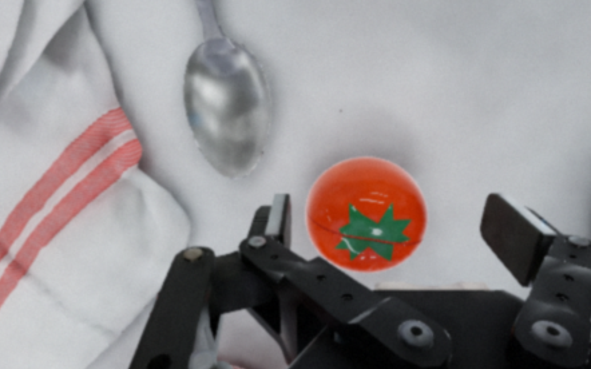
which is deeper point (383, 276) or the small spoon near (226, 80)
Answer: point (383, 276)
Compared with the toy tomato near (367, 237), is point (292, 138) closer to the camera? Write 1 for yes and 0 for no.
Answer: 0
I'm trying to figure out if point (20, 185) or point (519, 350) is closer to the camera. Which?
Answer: point (519, 350)
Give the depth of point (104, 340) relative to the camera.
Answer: about 0.238 m
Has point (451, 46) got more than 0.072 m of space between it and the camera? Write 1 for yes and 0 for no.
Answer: 1
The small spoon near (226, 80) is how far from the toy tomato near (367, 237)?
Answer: about 0.101 m
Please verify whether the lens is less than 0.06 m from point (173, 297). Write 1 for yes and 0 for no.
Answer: 0
